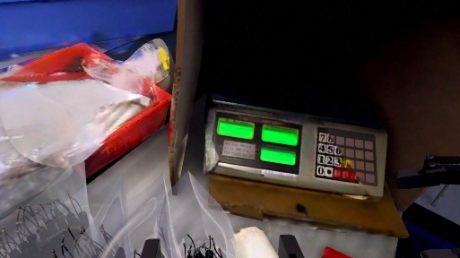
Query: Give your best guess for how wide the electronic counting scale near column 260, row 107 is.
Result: 34.3cm
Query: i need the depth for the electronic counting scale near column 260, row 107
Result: 52.6cm
